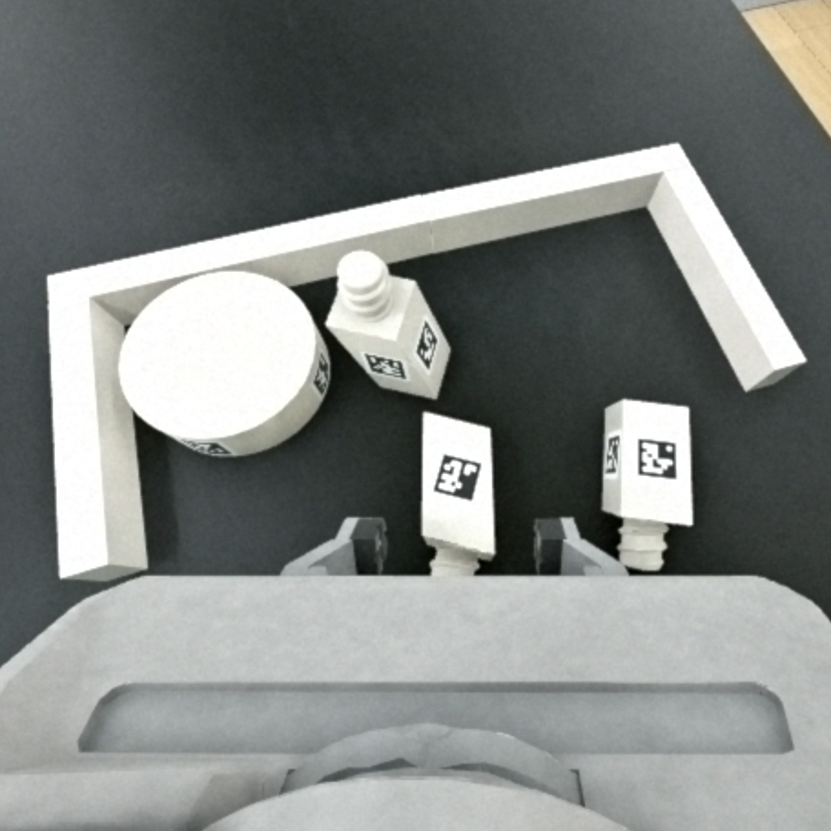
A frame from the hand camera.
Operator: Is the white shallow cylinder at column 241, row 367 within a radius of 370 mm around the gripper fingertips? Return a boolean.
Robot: True
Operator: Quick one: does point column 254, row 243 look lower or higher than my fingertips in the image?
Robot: Higher
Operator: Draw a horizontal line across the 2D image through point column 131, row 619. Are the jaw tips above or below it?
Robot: Above
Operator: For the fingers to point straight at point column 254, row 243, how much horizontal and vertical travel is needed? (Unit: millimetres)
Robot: Left by 123 mm / up by 109 mm
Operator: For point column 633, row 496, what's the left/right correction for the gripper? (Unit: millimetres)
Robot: Right by 82 mm
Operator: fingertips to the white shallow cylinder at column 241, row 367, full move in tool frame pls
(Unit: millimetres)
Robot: Left by 116 mm / up by 49 mm / forward by 78 mm
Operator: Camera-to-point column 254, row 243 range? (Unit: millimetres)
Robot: Roughly 272 mm
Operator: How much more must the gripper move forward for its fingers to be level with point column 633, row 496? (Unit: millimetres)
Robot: Roughly 38 mm
